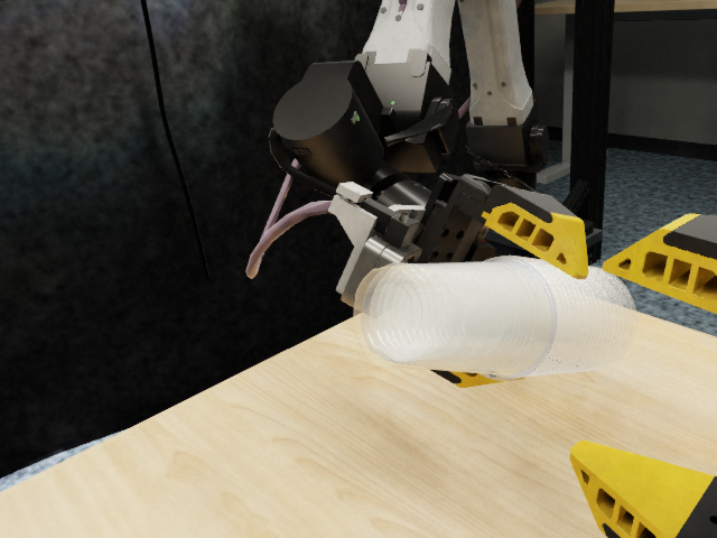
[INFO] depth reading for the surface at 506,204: 37.4 cm.
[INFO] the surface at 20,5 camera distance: 116.2 cm.
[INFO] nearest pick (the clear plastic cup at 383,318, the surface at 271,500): The clear plastic cup at 383,318.
